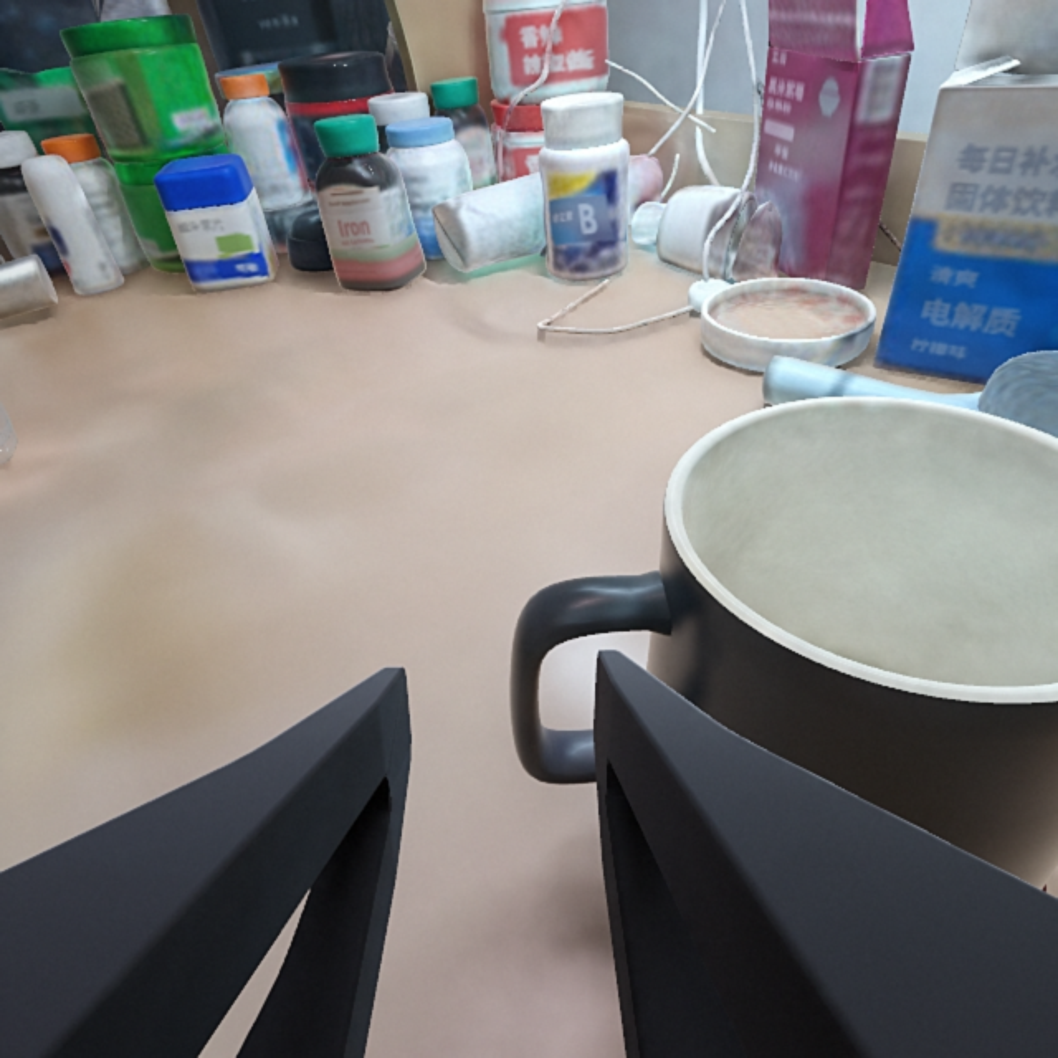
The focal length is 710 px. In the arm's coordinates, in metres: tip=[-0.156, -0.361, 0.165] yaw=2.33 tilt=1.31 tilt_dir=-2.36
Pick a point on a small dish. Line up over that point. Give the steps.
Small dish: pixel (795, 314)
Going straight down, the gripper lands at: (558, 1000)
Error right in the image ~ 0.154 m
Error up in the image ~ 0.345 m
Image right, in the arm's axes = (cos(yaw), sin(yaw)) = (cos(2.33), sin(2.33)) = (-0.688, 0.725)
Image up, in the arm's axes = (-sin(yaw), cos(yaw)) = (-0.725, -0.688)
Move = error right * image right + error up * image up = 0.154 * (-0.688, 0.725) + 0.345 * (-0.725, -0.688) = (-0.356, -0.126) m
New position = tip + move = (-0.156, -0.361) + (-0.356, -0.126) = (-0.512, -0.487) m
Distance to move = sqrt((-0.356)**2 + (-0.126)**2) = 0.378 m
Lined up already (within 0.02 m)? 0.378 >= 0.02, so no
